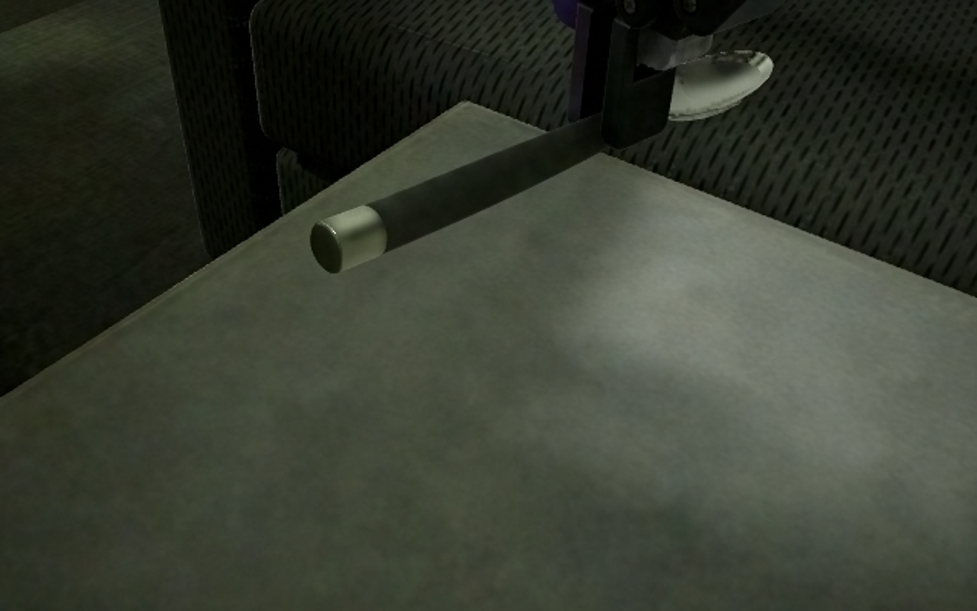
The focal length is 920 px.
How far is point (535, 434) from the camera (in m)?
0.413
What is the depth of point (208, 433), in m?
0.405
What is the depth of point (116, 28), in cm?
168.8
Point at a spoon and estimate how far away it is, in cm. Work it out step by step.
Position in the image: (516, 176)
Endpoints: (451, 170), (470, 216)
Apparent size = √((470 − 451)² + (216 − 170)²) = 50 px
Physical size ≈ 1.3 cm
Depth = focal length × physical size ÷ apparent size = 920 × 1.3 ÷ 50 = 23.9 cm
